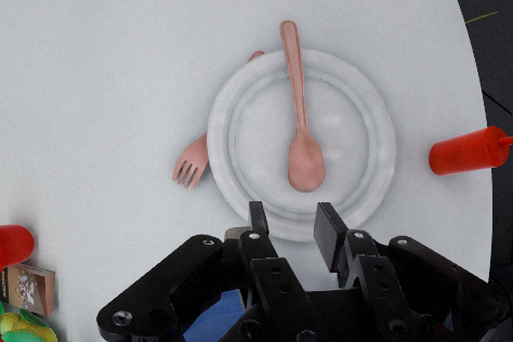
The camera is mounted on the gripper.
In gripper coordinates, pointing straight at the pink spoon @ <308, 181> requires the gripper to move down.
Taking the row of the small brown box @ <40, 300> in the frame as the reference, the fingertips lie above it.
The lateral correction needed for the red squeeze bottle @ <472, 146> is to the right.
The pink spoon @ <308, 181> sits 0.27 meters from the camera.
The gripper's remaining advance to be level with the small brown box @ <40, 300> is 0.05 meters.
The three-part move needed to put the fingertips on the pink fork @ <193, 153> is 0.07 meters left, 0.01 meters up and 0.11 meters forward.
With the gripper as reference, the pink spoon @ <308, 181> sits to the right.
